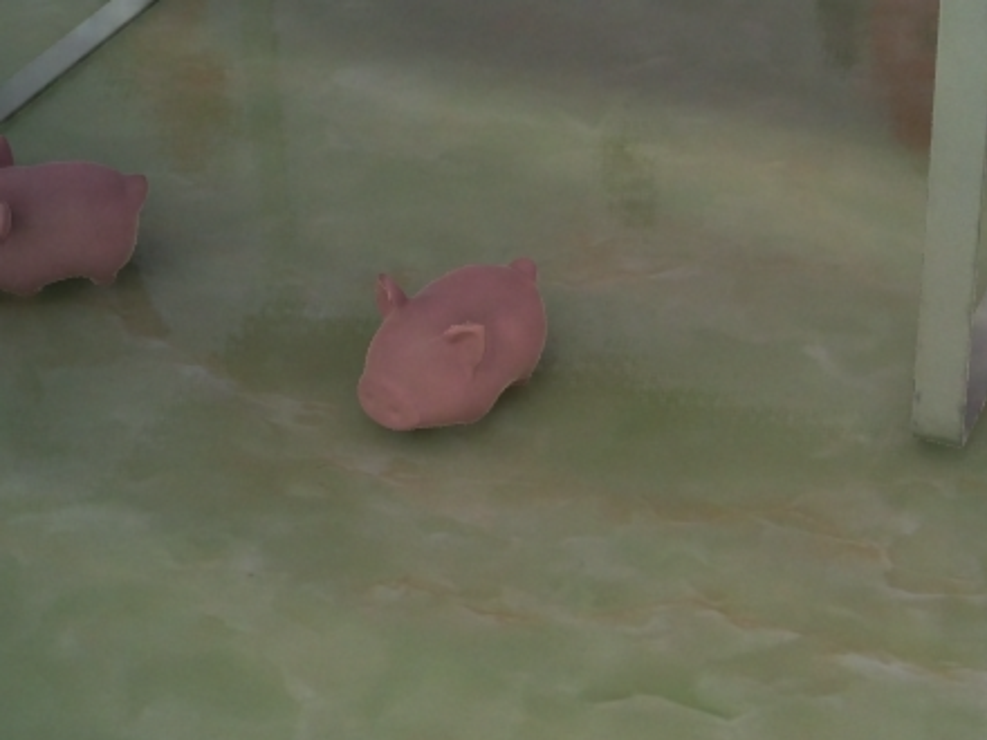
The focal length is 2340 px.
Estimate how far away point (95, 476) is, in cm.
50.9
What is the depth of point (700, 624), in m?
0.474
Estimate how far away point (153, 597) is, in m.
0.477
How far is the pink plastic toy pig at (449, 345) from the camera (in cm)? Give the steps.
True size ≈ 4.1 cm
Endpoints: (367, 355), (544, 335)
Size in the image = √((544 - 367)² + (355 - 335)²) = 178 px
Depth = focal length · true size / size in the image = 2340 · 4.1 / 178 = 53.9 cm
